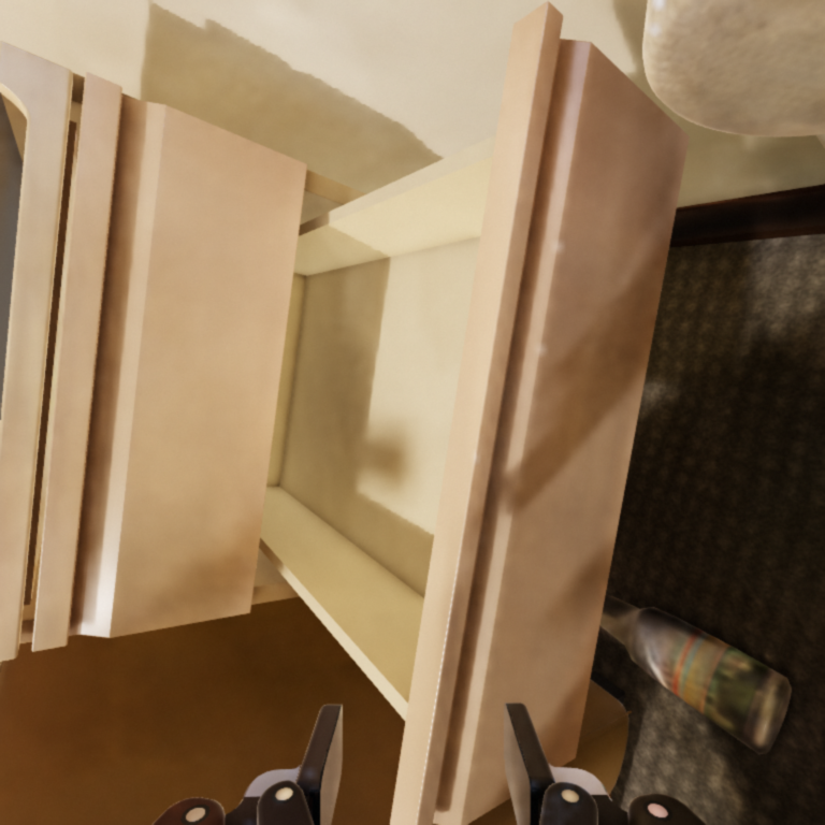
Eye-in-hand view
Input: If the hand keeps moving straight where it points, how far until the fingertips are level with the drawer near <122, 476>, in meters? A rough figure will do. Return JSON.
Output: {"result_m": 0.18}
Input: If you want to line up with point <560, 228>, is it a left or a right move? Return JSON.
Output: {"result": "right"}
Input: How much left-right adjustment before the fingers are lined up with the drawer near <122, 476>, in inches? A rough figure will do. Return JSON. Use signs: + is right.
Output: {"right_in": -8}
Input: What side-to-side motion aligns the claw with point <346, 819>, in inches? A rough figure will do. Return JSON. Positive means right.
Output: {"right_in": -2}
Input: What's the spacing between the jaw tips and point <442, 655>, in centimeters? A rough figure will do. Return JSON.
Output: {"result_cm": 6}
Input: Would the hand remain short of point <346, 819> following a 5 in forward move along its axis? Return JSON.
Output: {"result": true}
